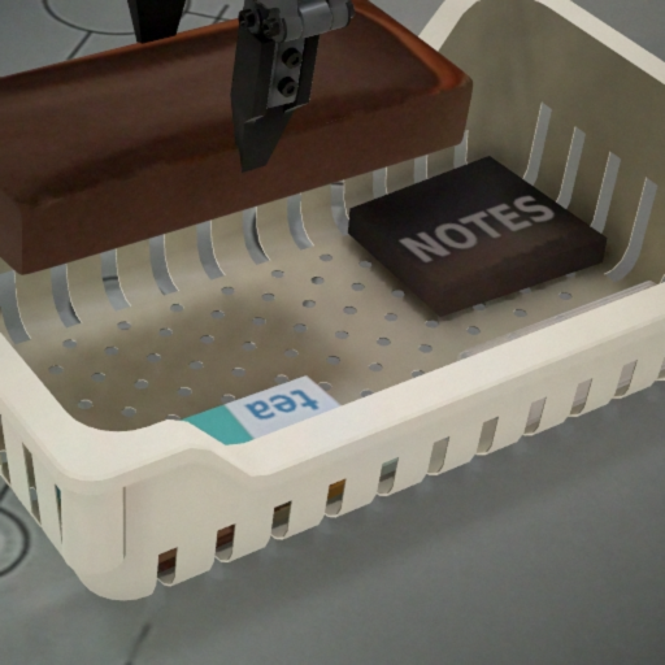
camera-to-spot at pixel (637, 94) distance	69.5 centimeters
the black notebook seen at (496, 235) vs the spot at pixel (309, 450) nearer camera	the spot at pixel (309, 450)
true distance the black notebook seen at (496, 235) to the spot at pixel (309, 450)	20.0 centimeters
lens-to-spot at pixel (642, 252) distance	71.4 centimeters
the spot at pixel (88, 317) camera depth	67.7 centimeters
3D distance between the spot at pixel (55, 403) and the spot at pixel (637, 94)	28.6 centimeters
